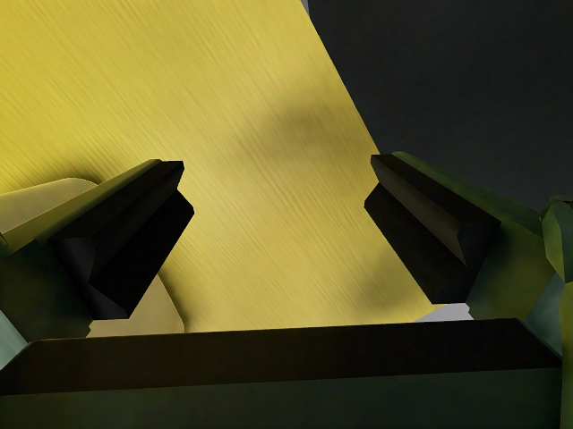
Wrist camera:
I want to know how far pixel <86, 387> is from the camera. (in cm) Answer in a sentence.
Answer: Pixel <86, 387> is at a depth of 2 centimetres.
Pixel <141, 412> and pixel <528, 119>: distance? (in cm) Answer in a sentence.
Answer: The direct distance between pixel <141, 412> and pixel <528, 119> works out to 41 centimetres.
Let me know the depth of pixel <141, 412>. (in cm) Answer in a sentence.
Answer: From where the picture was taken, pixel <141, 412> is about 2 centimetres away.
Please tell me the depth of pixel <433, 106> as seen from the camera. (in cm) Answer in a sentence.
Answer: The estimated depth of pixel <433, 106> from the camera is 42 centimetres.
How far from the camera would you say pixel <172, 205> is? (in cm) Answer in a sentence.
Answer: From the lens, pixel <172, 205> is about 8 centimetres away.
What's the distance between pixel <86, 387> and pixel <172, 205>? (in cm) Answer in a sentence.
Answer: The estimated distance from pixel <172, 205> to pixel <86, 387> is 7 centimetres.
